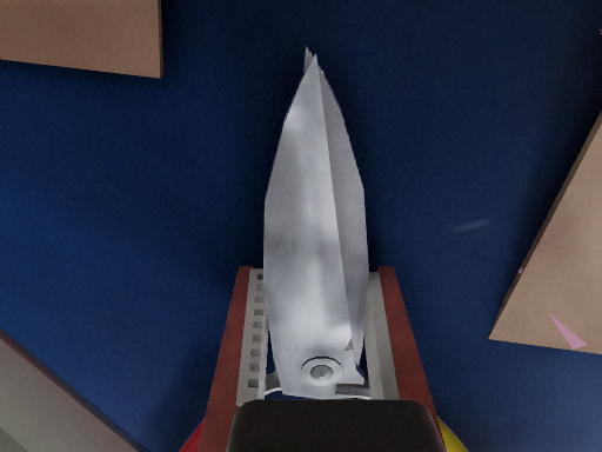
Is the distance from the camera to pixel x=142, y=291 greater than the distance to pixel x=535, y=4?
Yes
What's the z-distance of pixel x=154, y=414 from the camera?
About 193 mm
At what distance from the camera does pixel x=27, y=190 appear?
About 142 mm
